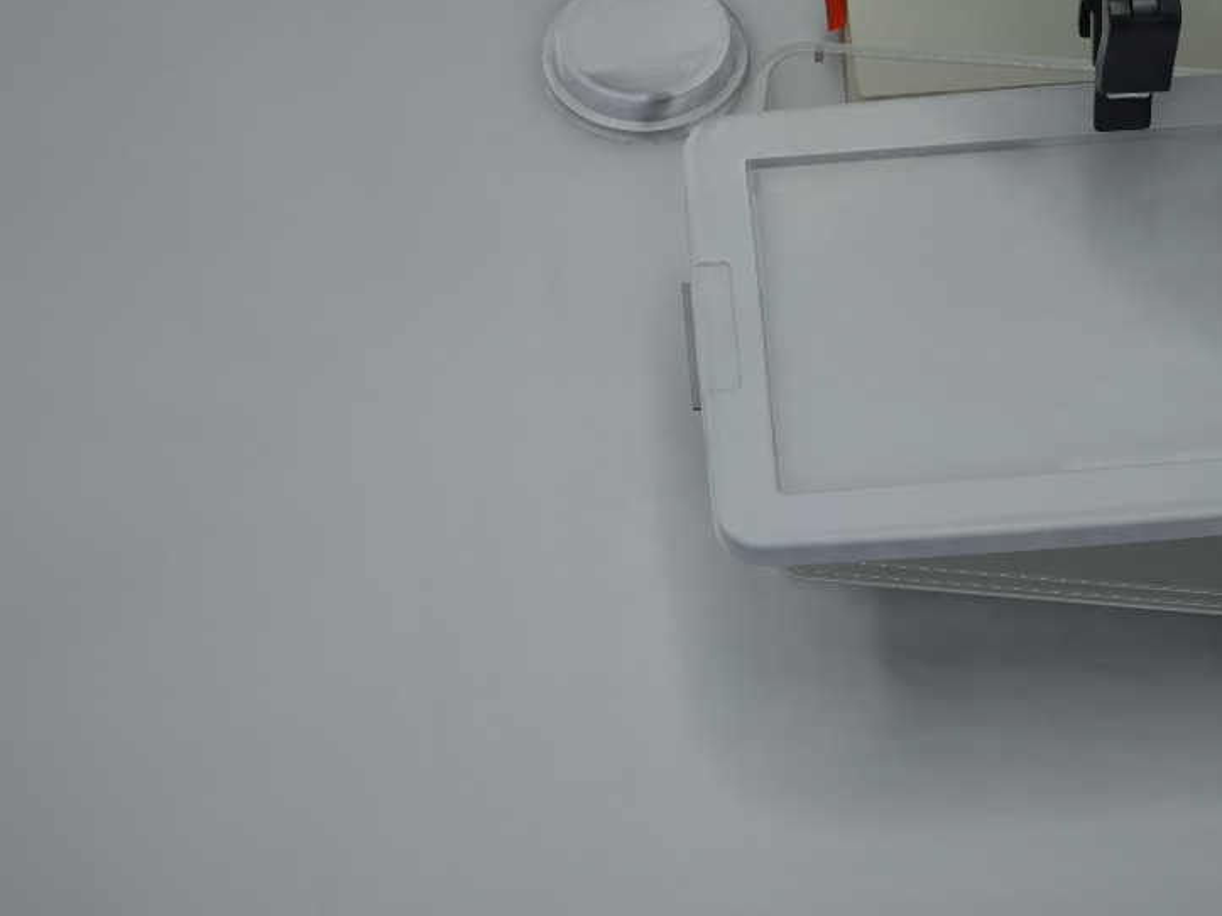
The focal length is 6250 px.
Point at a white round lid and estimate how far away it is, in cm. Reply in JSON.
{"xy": [611, 83], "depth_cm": 259.5}
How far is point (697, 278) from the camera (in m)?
2.395
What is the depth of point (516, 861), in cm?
237.7
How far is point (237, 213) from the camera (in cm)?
257.4
